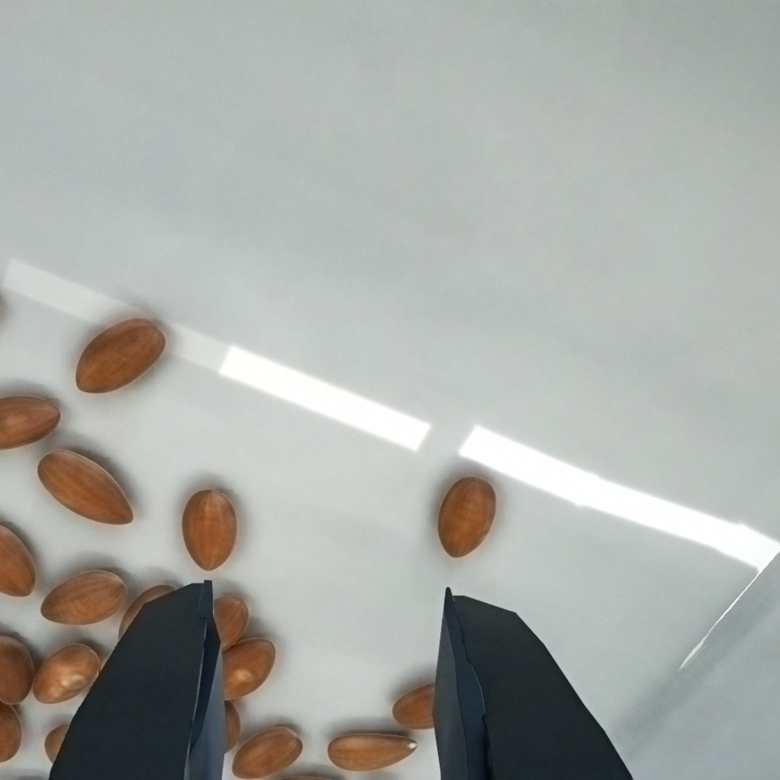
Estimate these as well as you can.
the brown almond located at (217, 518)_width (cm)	1.3
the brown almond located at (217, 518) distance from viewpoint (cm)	17.3
